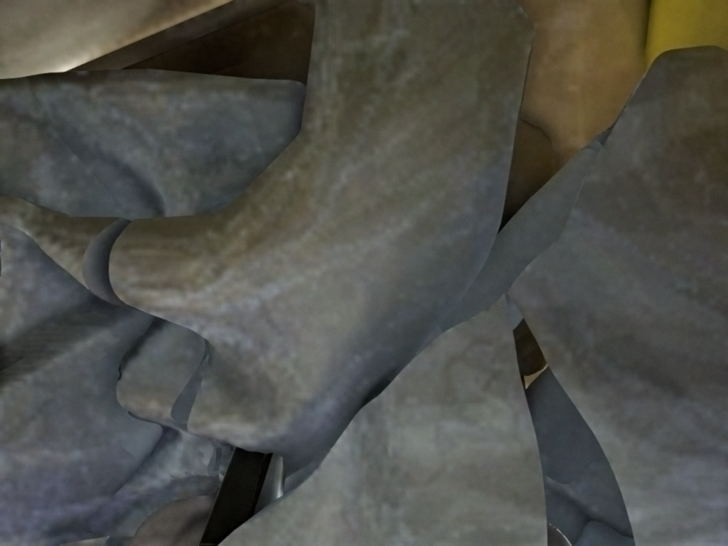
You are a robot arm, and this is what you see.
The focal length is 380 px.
**Question:** From the camera, how far is the spot at column 213, row 465, in metres? Number only.
**Answer:** 0.141

**Question:** Could you estimate how far the spot at column 167, row 508 is from the camera, in metres? Number only.
**Answer:** 0.065

**Question:** What distance is the spot at column 580, row 433 from the camera at, in metres? Number only.
**Answer:** 0.122

**Question:** Distance, the spot at column 569, row 430 to the spot at column 580, row 433, in metres? Number only.
**Answer:** 0.007

